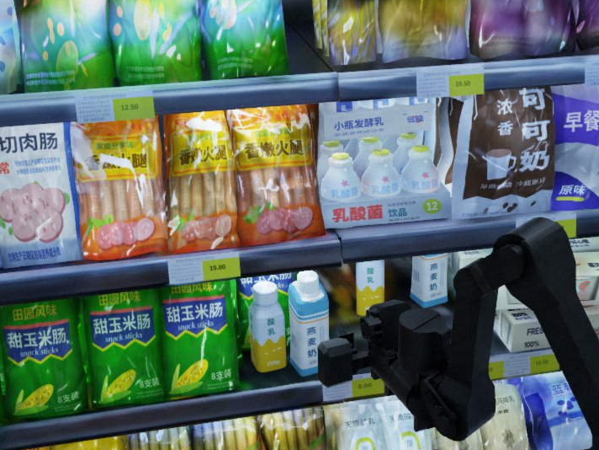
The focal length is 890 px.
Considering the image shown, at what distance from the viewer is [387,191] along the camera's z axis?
49.26 inches

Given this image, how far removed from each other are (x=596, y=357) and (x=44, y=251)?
0.701 m

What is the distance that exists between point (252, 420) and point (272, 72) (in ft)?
1.936

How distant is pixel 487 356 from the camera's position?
3.454ft

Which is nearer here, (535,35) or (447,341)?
(447,341)

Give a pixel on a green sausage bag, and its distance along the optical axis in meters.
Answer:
(209, 307), 1.275 meters

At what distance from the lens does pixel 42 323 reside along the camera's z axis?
1.222m

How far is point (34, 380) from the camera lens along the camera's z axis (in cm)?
122.8

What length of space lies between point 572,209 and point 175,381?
0.625m

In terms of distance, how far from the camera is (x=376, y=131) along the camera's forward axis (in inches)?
51.76

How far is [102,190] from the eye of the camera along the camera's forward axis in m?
1.187

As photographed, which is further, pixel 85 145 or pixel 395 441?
pixel 395 441

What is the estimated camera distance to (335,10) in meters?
1.149

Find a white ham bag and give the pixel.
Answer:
(40, 234)

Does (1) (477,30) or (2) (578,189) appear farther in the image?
(2) (578,189)

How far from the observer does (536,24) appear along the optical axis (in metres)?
1.193

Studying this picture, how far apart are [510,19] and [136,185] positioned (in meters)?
0.547

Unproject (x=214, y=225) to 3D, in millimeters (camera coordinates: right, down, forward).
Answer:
(-113, 1, 1202)

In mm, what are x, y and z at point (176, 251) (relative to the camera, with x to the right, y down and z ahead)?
(-165, 35, 1203)
